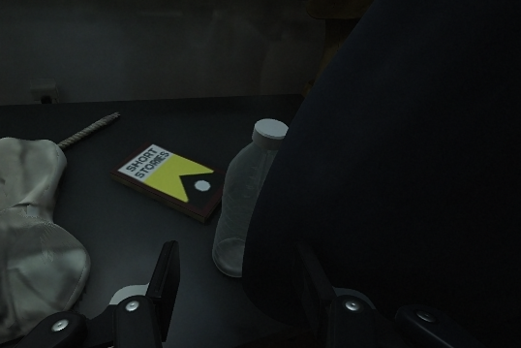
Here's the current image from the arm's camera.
Q: Check whether the end effector's approach axis comes within 1.4 cm of pixel (269,261).
A: nope
Q: What distance is the book at (154,166) from the robot's fingertips?
A: about 35.1 cm
Q: The distance from the gripper fingertips to pixel (123,175) is what?
A: about 34.2 cm
